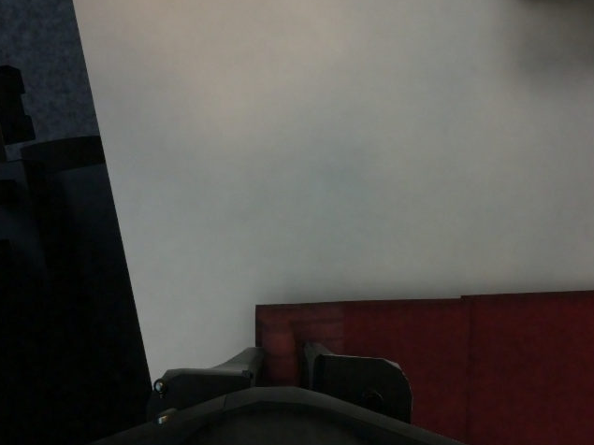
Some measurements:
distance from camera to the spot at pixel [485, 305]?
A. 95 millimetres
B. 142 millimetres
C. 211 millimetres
C.
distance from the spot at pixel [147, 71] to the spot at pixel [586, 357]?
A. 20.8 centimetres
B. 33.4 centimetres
A.
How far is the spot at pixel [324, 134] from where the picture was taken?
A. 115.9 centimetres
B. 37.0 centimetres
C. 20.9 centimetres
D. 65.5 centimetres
C.
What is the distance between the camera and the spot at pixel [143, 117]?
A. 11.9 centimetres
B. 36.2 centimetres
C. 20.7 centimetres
C.
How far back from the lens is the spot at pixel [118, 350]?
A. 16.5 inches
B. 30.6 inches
B.
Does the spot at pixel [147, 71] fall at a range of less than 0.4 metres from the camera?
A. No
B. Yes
B.
